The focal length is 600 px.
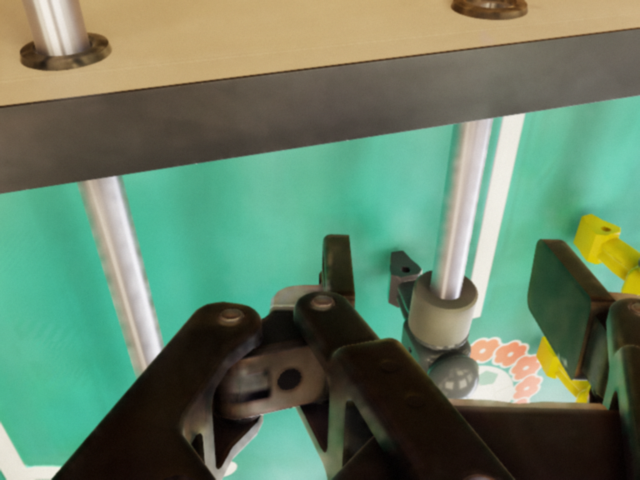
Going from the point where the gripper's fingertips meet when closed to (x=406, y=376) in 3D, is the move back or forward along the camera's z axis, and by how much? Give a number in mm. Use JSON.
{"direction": "back", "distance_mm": 78}

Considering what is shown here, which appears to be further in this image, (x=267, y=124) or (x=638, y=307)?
(x=267, y=124)

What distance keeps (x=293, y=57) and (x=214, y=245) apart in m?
0.176

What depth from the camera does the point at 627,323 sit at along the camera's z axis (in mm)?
117

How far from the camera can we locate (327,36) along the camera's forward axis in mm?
199

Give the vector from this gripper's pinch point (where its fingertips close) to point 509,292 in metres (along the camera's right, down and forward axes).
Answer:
(0.108, 0.033, 0.275)

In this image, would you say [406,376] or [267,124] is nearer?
[406,376]

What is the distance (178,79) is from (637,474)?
0.147 metres

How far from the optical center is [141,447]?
84 mm

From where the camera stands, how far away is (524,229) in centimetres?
41.1

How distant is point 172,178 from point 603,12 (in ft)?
0.683

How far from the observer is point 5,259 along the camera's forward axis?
1.013 ft

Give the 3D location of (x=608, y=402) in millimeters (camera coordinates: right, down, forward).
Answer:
(51, 29, 106)

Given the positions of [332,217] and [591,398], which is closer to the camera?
[591,398]

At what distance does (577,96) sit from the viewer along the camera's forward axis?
0.700 ft

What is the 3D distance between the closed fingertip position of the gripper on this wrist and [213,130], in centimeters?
7.7

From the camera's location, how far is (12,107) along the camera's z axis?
0.523 ft

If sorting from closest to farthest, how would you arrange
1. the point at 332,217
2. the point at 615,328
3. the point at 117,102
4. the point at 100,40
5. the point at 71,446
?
the point at 615,328 < the point at 117,102 < the point at 100,40 < the point at 332,217 < the point at 71,446

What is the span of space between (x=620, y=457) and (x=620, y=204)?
1.252 ft

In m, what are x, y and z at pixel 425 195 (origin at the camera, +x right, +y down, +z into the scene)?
(0.065, -0.027, 0.366)

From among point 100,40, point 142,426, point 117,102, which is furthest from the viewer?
point 100,40

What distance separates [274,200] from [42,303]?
14.1 centimetres

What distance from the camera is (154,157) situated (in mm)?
180

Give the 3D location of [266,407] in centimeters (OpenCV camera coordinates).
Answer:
(-1.1, 3.4, 12.2)

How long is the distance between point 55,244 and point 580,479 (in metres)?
0.289

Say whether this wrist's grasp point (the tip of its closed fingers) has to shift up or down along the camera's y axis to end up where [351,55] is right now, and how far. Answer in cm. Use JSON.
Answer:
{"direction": "up", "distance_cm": 6.4}

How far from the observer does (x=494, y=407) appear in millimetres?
98
